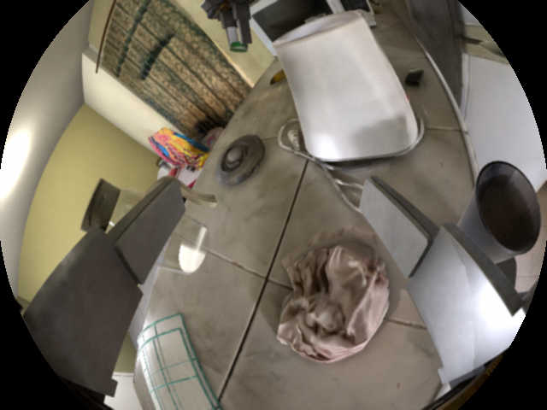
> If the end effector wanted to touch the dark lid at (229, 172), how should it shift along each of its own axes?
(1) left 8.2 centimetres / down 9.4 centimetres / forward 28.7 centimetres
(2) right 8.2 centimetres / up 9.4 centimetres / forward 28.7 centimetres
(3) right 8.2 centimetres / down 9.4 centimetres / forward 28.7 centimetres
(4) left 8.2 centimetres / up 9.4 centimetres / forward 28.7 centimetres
1
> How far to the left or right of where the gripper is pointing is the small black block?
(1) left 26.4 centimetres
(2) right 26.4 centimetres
2
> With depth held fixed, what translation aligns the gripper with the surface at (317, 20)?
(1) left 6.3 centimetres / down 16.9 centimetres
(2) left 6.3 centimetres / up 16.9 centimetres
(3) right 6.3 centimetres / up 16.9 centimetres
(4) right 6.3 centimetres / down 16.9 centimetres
3
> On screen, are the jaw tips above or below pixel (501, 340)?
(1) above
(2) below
1
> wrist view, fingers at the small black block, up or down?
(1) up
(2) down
1
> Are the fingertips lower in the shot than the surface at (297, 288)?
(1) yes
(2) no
2
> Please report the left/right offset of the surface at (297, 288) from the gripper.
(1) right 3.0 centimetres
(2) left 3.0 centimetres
1
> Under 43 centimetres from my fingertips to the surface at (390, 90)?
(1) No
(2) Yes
2
